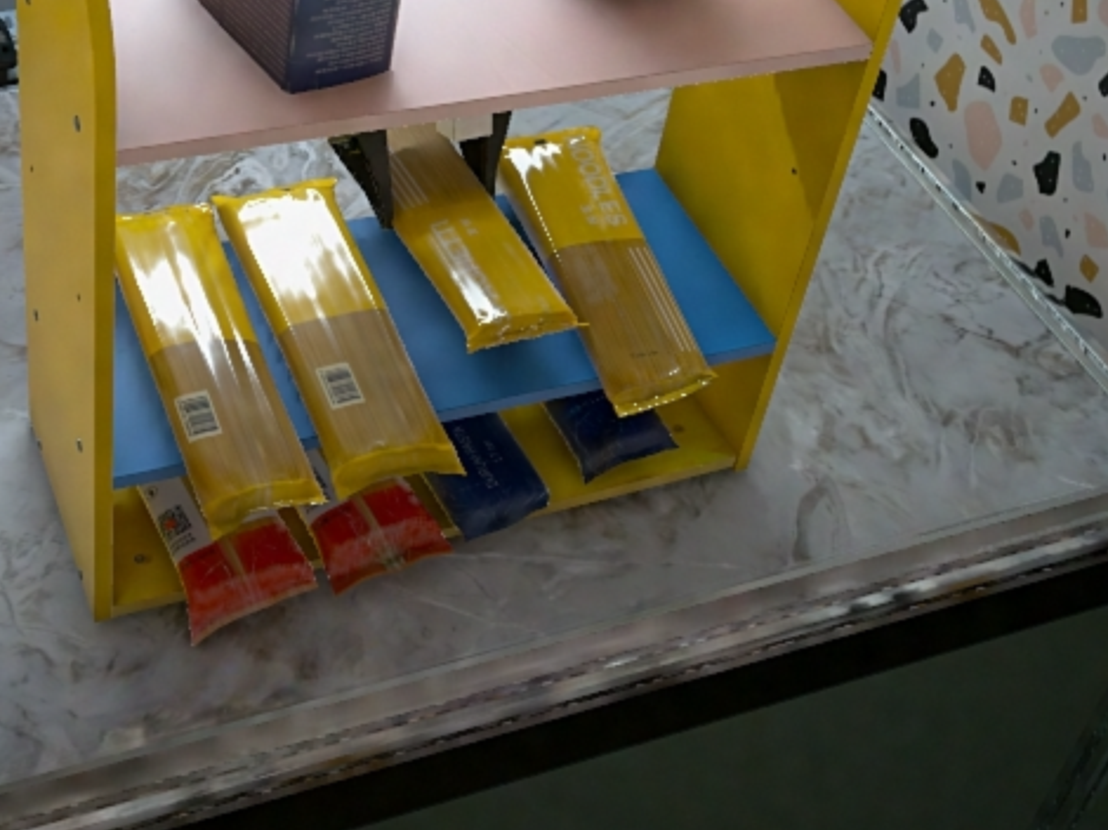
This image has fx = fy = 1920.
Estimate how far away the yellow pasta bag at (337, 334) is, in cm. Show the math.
True size: about 8.0 cm
Edge pixels: (283, 358), (388, 313)
Size in the image = sqrt((388 - 283)^2 + (358 - 313)^2) = 114 px
Distance = focal length * true size / size in the image = 1920 * 8.0 / 114 = 134.7 cm
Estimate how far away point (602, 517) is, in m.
1.420
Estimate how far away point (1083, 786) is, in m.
1.758
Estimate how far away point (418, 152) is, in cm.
142.7
